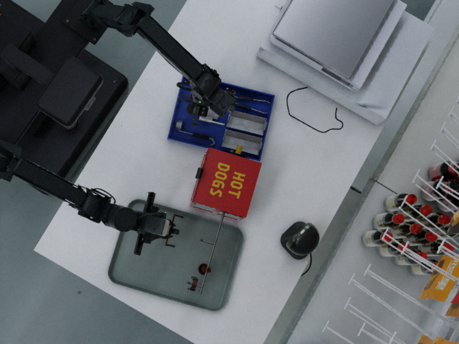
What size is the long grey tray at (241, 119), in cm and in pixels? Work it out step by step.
True size ≈ 11.5 cm
Opposite edges: (227, 118), (265, 127)
Apparent size = √((265 − 227)² + (127 − 118)²) = 39 px
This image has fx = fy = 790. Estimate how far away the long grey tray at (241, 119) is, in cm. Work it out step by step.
Depth = focal length × true size / apparent size = 790 × 11.5 / 39 = 232.9 cm
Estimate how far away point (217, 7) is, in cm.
240.9
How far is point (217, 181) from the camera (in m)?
2.154
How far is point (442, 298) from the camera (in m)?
2.027
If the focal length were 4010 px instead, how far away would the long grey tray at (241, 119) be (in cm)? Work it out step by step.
Depth = focal length × true size / apparent size = 4010 × 11.5 / 39 = 1182.4 cm
